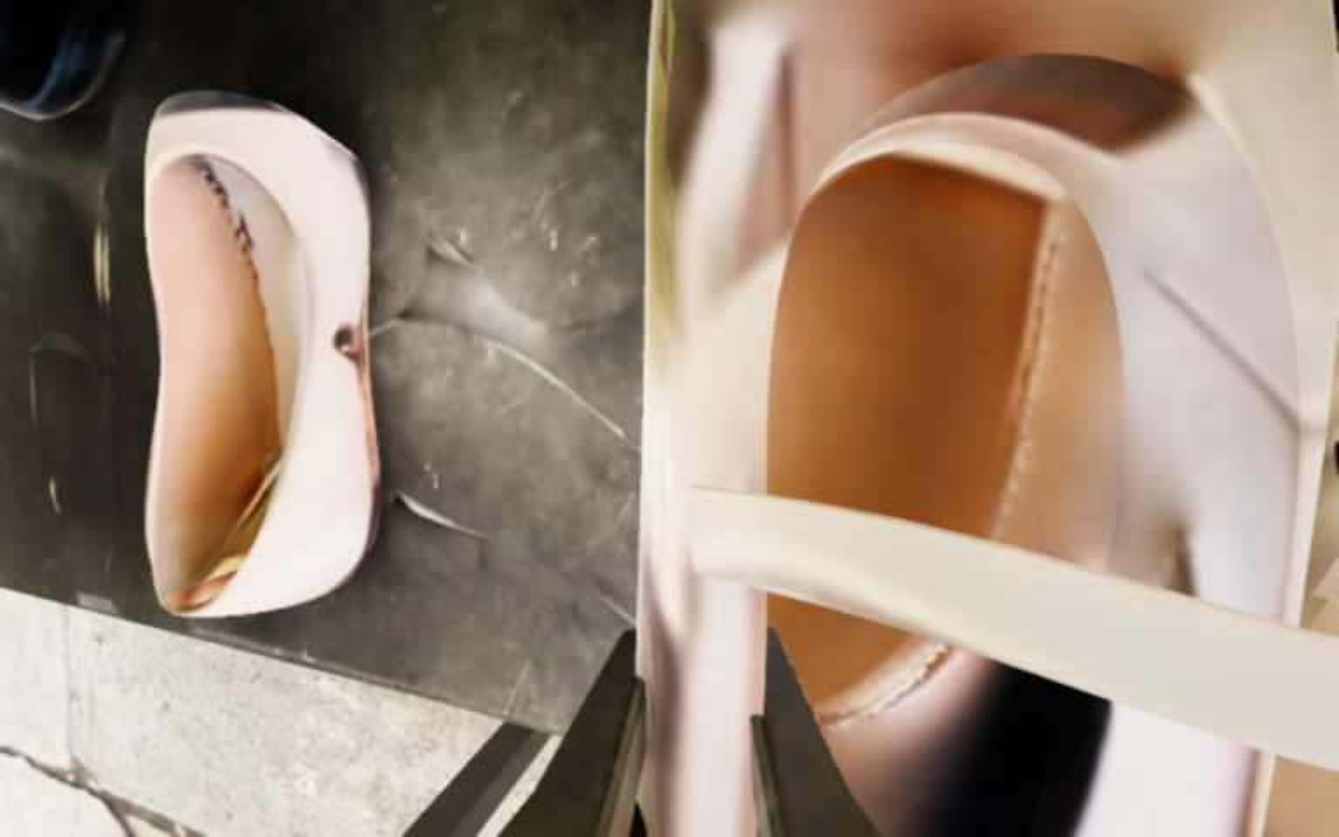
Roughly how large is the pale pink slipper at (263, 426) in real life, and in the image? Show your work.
Real span ≈ 18.5 cm
Edge pixels: (263, 99), (263, 612)
Span in the image = 612 − 99 = 513 px
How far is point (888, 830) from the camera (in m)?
0.124
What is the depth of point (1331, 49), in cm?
7.8
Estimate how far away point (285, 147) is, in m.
0.217
